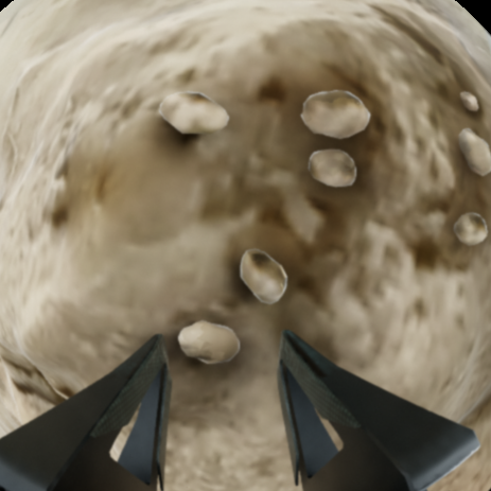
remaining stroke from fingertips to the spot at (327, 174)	1.4 cm
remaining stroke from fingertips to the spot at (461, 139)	0.5 cm
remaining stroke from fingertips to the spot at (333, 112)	0.9 cm
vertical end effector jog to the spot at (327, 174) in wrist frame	6.7 cm up
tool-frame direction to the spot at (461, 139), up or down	up
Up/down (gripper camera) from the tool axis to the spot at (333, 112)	up
